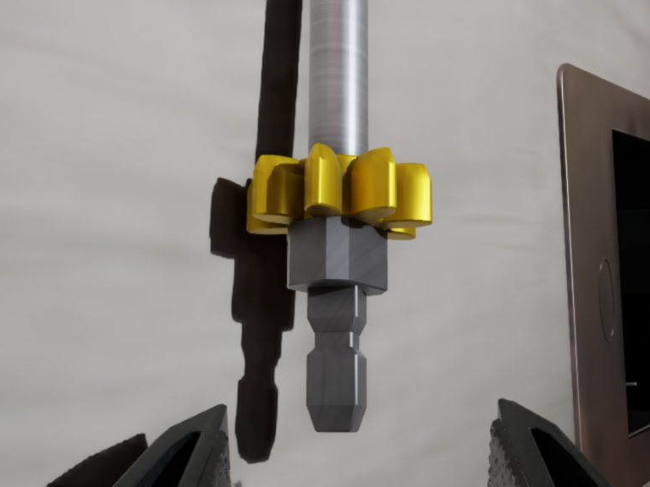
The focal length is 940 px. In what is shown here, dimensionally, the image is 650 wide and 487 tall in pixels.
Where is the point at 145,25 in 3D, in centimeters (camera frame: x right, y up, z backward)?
(-2.7, 3.3, -14.2)

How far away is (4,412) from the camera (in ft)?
0.389

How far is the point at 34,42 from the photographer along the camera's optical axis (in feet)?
0.411

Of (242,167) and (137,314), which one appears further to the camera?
(242,167)

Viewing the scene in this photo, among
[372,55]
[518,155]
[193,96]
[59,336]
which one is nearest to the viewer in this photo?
[59,336]

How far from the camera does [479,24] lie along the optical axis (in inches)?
9.20

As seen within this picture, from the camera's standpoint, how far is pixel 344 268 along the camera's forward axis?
14.3 centimetres

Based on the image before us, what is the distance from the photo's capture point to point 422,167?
151 millimetres

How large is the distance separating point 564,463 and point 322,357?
1.83 inches

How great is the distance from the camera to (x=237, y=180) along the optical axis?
0.513 ft

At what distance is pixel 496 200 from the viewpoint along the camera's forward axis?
236mm

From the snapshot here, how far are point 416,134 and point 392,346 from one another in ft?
0.155

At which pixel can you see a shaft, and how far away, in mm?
[353, 186], 145 mm

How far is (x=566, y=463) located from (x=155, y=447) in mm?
48

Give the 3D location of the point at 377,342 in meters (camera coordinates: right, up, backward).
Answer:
(0.010, -0.020, -0.188)

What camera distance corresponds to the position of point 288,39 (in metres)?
0.170

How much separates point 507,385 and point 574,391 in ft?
0.141

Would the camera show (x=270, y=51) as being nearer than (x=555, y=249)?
Yes
